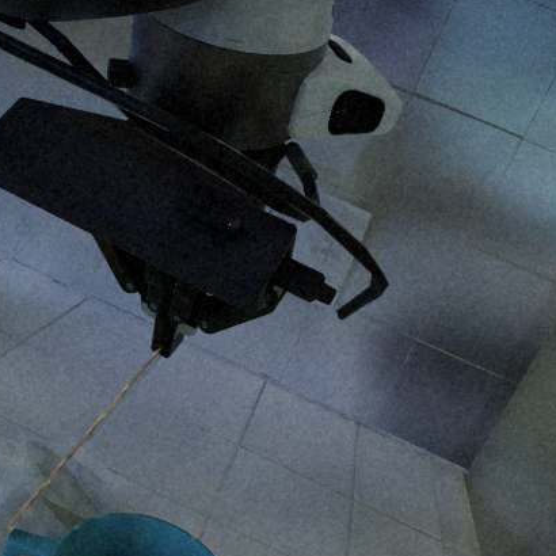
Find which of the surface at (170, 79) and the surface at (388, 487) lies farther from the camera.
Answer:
the surface at (388, 487)
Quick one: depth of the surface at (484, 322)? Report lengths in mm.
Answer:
695 millimeters
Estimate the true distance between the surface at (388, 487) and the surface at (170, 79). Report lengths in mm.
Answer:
489 millimeters
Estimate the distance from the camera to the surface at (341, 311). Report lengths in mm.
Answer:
258 millimeters
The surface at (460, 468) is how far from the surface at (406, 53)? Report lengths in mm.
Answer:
440 millimeters
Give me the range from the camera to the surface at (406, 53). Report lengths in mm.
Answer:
640 millimeters
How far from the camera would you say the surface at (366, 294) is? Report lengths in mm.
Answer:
241 millimeters
